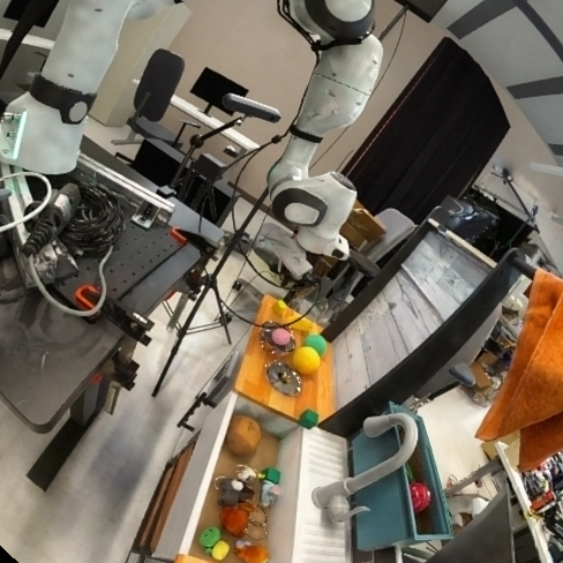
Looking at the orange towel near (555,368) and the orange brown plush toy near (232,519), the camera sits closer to the orange towel.
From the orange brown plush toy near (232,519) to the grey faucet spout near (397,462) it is 26.2 cm.
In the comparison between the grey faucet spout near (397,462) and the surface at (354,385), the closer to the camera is the grey faucet spout near (397,462).
